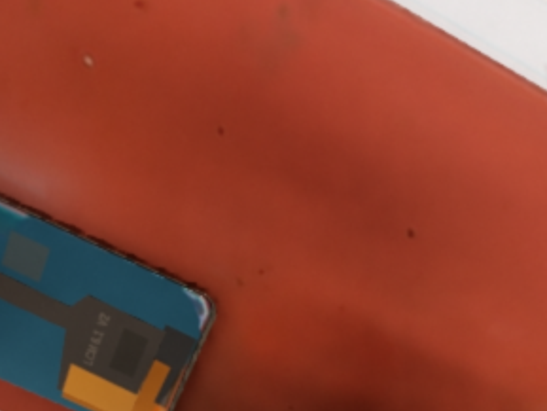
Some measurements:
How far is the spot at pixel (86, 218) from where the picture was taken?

15.0 cm.

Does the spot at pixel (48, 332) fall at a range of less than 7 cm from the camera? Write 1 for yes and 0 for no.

0

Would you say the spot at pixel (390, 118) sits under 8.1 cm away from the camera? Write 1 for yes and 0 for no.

0

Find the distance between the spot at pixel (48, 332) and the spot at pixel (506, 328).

16.2 cm.

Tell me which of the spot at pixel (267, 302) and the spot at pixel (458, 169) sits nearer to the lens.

The spot at pixel (458, 169).

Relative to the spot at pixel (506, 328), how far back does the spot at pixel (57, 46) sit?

2.5 cm.

